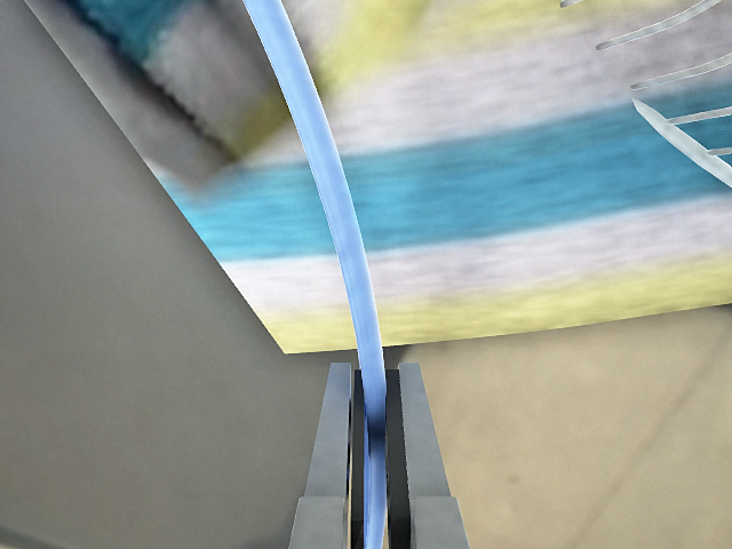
Query: Tell me the distance between the point at [639, 6] and the white wire fan cage located at [663, 129].
Result: approx. 26 millimetres
Query: Can you tell me which is farther away, the point at [651, 135] or the point at [353, 225]?
Result: the point at [651, 135]
Query: Tell me which of the point at [527, 454] and the white wire fan cage located at [663, 129] sits nearer to the lens.
Result: the white wire fan cage located at [663, 129]
Query: Let me know the depth of the point at [63, 190].
Result: approx. 175 millimetres
Query: Is it more than 80 millimetres from the camera to the point at [643, 96]? True or false?
Result: true
Query: Give the depth of the point at [342, 82] relative to the camera.
Result: approx. 156 millimetres
Query: Along the viewing direction, how far away is the point at [639, 6]?
Result: approx. 147 millimetres
